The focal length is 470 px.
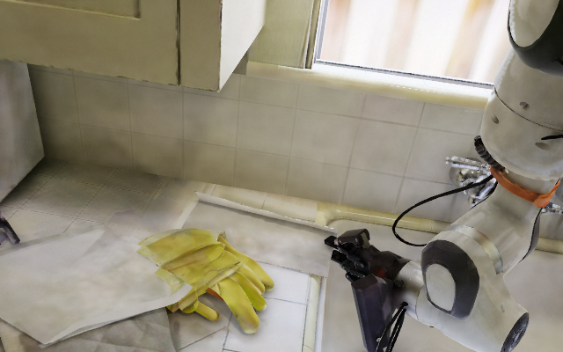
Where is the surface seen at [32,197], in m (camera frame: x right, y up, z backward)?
(-0.478, -0.041, -0.895)

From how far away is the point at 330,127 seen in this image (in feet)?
2.944

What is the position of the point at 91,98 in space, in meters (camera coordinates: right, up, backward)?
(-0.378, 0.155, -0.931)

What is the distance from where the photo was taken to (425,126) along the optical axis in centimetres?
87.2

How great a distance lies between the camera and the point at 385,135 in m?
0.892

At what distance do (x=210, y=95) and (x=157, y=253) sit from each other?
319mm

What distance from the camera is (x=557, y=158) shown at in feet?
1.452

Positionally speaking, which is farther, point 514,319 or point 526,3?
point 514,319

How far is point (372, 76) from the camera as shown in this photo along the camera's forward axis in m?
0.866

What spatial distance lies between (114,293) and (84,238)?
17.0 cm

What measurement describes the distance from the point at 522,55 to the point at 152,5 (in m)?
0.367

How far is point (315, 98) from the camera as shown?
87.1 centimetres

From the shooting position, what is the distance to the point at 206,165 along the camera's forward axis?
3.206ft

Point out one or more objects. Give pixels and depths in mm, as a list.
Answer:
- faucet lever (453, 163): 802 mm
- white sheet (34, 293): 670 mm
- yellow gloves (241, 281): 715 mm

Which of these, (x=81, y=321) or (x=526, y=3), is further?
(x=81, y=321)

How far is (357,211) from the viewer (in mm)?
975

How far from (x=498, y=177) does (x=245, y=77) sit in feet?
1.541

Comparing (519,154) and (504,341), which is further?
(504,341)
